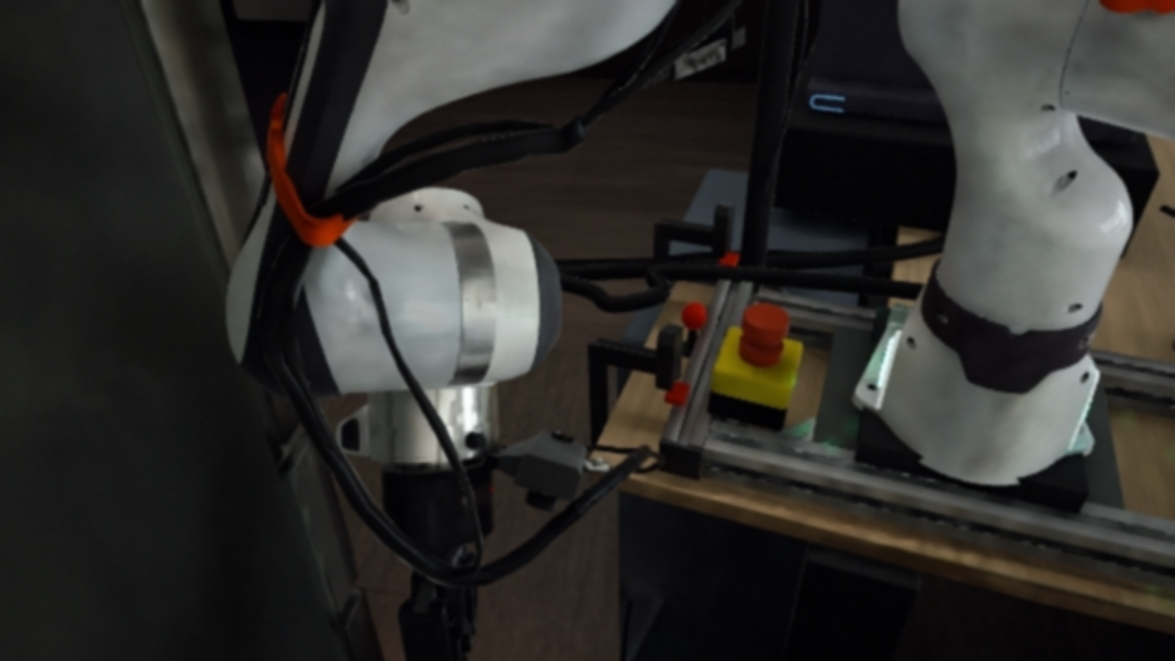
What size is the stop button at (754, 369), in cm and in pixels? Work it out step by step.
True size: about 10.7 cm
Opposite edges: (742, 422), (771, 305)
Apparent size = sqrt((771 - 742)^2 + (422 - 305)^2) = 121 px
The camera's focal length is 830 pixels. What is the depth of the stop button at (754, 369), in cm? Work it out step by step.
Distance from the camera = focal length * true size / apparent size = 830 * 10.7 / 121 = 73.4 cm
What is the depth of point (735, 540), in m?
1.031
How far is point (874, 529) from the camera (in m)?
0.680
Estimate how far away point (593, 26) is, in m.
0.313
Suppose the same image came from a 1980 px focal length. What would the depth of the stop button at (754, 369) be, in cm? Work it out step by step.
Distance from the camera = focal length * true size / apparent size = 1980 * 10.7 / 121 = 175.1 cm
